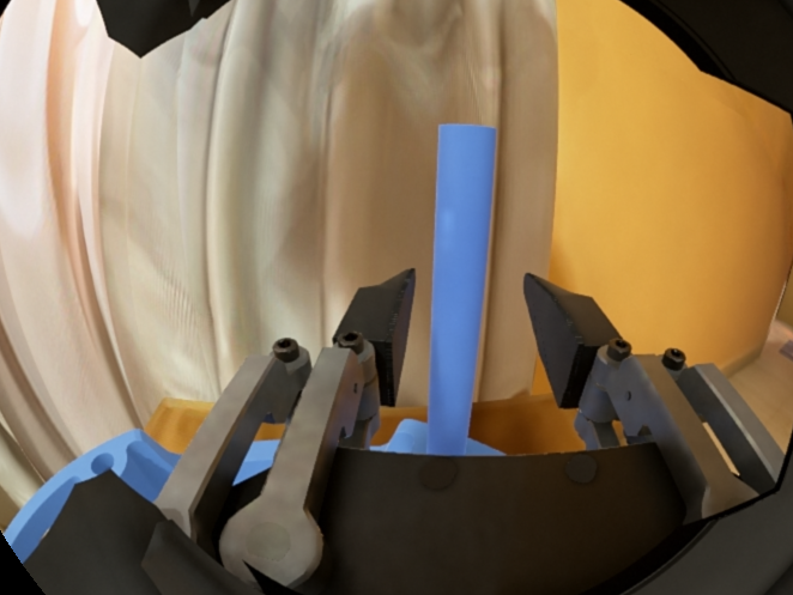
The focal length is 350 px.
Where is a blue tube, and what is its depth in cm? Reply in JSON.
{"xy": [458, 243], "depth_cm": 12.5}
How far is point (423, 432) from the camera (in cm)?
19.2
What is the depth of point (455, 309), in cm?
13.4
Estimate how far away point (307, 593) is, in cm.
2.2
